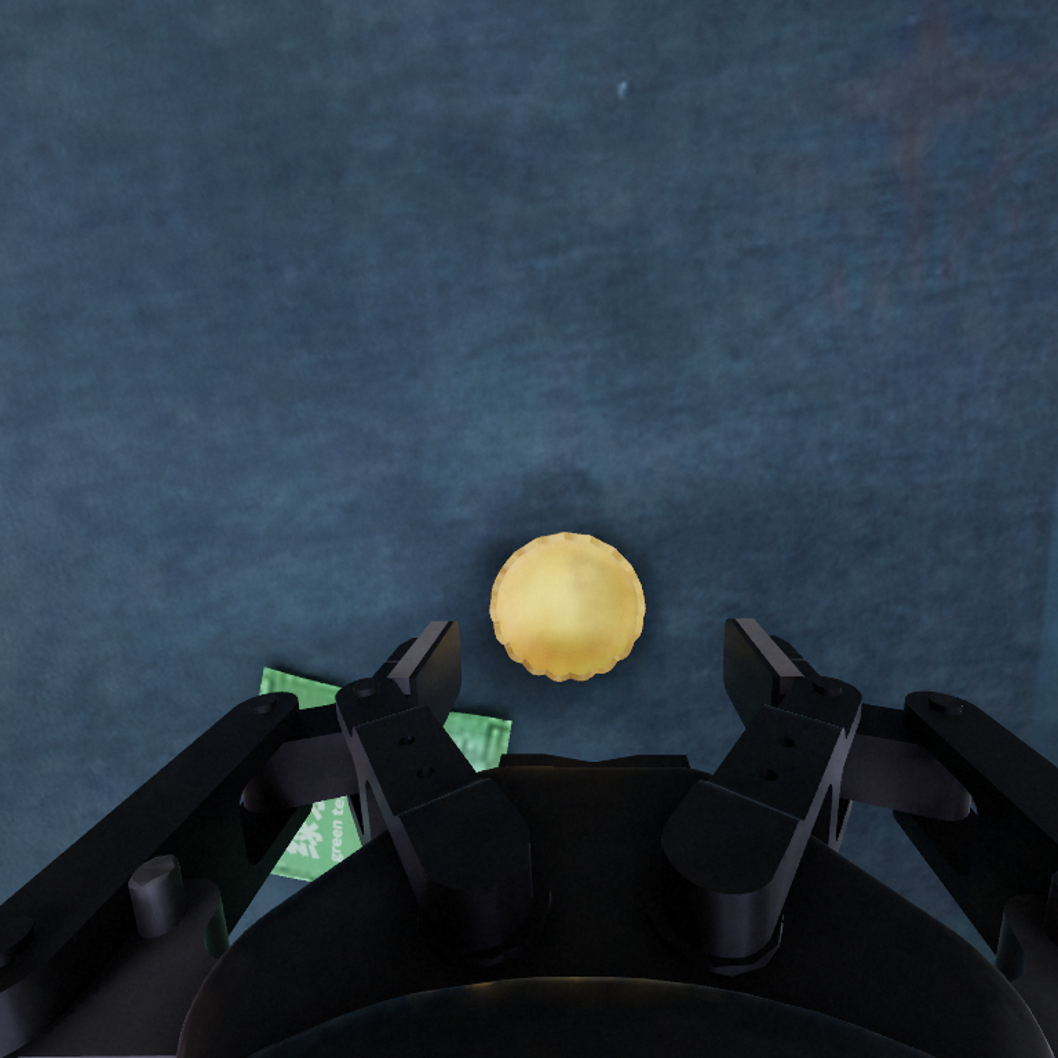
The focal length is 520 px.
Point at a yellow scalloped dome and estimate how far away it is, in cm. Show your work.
Location: (568, 595)
Edge pixels: (490, 606), (644, 606)
Apparent size = 644 - 490 = 154 px
Actual size ~ 4.7 cm
Depth = focal length * actual size / apparent size = 520 * 4.7 / 154 = 15.9 cm
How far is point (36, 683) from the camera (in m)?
0.193
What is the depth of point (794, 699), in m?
0.098
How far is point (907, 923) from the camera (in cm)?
5.5
